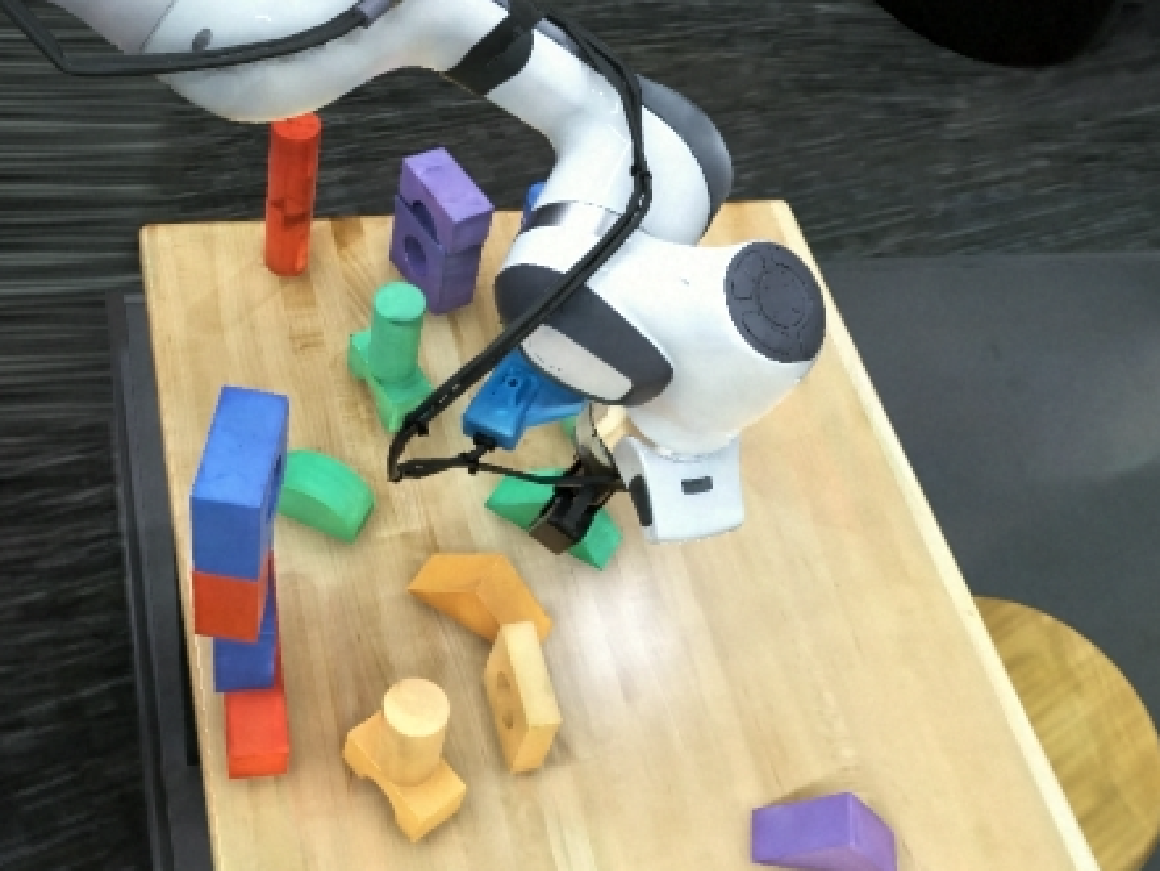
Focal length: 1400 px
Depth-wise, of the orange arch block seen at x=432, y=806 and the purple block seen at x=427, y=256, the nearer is the orange arch block.
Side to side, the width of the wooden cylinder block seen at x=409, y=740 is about 39 millimeters.
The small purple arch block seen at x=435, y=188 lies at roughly 1100 millimeters from the camera.
